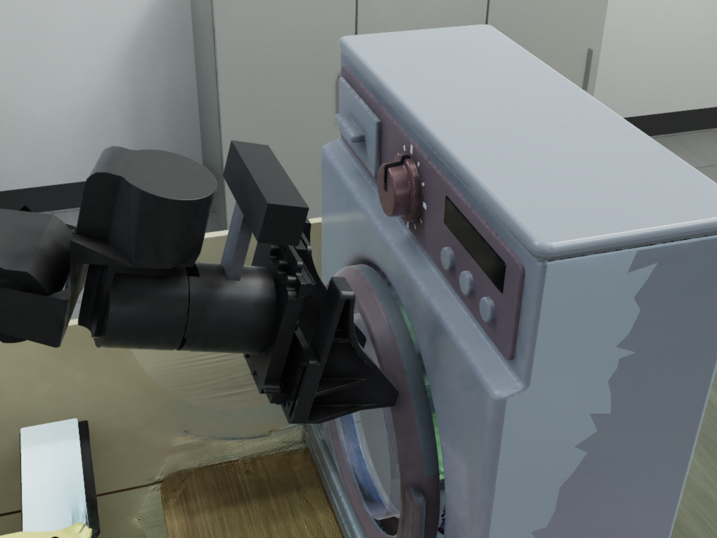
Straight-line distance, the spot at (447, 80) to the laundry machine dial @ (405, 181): 4 inches.
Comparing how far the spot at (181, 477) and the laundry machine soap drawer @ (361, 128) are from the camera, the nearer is the laundry machine soap drawer @ (361, 128).
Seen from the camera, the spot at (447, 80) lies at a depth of 28 inches.
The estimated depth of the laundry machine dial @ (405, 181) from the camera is 26 inches.
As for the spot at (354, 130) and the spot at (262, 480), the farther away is the spot at (262, 480).
